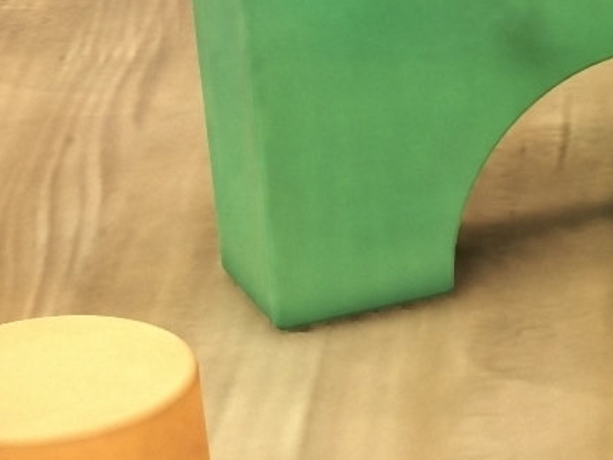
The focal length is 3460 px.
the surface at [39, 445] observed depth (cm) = 42.6
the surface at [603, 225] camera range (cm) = 68.4
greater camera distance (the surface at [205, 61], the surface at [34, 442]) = surface at [205, 61]
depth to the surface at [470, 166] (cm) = 64.9
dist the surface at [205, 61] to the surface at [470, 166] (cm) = 5.5
